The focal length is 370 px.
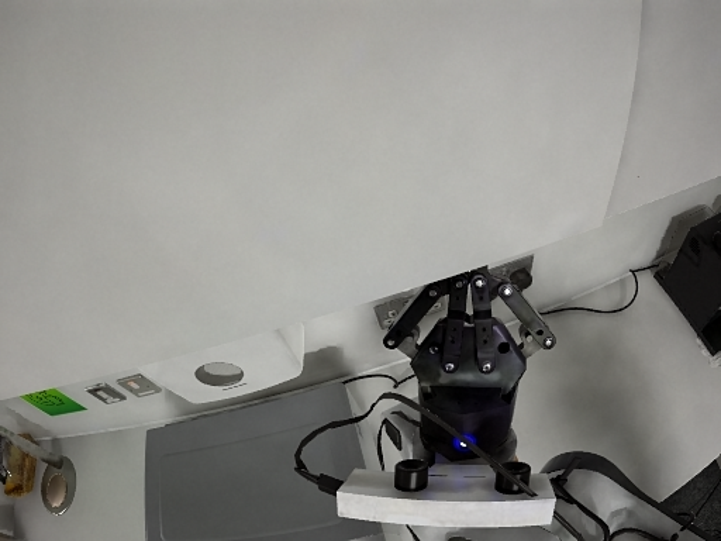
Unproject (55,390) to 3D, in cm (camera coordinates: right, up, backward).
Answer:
(-81.4, -32.1, -70.2)

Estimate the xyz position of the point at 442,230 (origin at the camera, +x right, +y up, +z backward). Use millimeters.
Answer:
(43, 21, -189)

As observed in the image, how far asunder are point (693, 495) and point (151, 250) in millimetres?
2117

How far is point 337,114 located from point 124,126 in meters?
0.084

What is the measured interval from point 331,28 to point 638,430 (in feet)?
3.034

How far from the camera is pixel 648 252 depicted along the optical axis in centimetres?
82.6

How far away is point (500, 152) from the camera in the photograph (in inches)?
6.28

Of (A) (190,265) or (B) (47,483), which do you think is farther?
(B) (47,483)

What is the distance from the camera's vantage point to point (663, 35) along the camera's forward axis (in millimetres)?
122

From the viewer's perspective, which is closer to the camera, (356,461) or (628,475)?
(356,461)

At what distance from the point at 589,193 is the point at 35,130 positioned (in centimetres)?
28.7

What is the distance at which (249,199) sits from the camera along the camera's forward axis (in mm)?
152

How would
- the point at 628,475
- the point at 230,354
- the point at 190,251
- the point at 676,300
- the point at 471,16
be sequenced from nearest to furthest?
the point at 471,16
the point at 190,251
the point at 230,354
the point at 628,475
the point at 676,300

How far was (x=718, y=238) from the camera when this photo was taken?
1.899 feet

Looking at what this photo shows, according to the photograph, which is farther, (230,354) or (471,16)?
(230,354)

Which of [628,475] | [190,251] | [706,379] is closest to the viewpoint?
[190,251]

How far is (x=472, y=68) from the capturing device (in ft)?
0.417

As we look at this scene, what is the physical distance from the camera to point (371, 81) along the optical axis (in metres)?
0.125

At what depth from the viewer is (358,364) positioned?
850 millimetres

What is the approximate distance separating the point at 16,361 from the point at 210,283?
0.205m

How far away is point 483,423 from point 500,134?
0.183m

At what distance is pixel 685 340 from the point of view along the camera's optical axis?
0.693 metres

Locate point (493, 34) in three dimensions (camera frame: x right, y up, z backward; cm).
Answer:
(5.2, 9.3, -11.7)
